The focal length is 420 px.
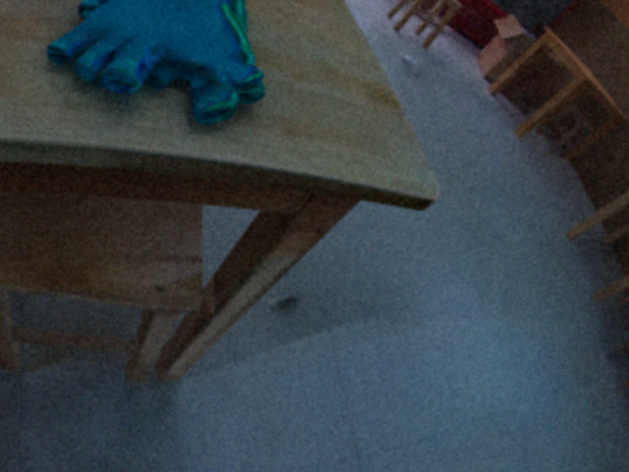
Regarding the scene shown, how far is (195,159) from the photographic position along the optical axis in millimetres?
247

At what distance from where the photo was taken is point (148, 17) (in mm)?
241

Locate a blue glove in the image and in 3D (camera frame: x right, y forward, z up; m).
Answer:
(130, 22), at (-0.115, 0.233, 0.141)

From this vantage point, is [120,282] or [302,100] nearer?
[302,100]

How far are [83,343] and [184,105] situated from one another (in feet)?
1.820

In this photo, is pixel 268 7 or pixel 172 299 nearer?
pixel 268 7

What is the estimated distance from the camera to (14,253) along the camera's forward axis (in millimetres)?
427

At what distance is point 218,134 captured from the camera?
0.870 ft

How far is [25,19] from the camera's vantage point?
0.234m

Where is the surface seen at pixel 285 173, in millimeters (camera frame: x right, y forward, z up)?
(-19, 282, 42)

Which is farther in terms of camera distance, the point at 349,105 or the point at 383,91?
the point at 383,91

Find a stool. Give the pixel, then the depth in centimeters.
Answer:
[148,239], 53.8 centimeters

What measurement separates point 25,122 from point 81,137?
0.119 feet

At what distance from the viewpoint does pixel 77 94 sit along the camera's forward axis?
0.224 metres

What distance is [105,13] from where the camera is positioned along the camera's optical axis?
0.227m

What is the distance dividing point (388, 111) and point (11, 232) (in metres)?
0.463

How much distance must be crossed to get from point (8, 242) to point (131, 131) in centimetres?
33.9

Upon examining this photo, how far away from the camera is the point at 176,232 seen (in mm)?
565

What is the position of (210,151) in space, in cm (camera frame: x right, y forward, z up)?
(-6.3, 25.4, 5.3)
